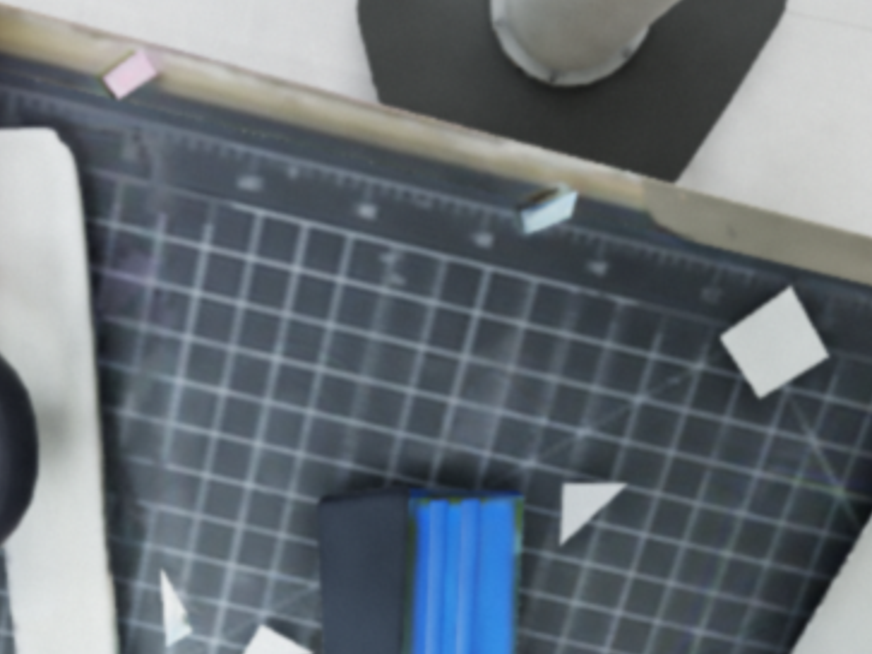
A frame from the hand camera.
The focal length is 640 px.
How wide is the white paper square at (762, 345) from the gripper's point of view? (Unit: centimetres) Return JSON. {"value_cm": 1.7}
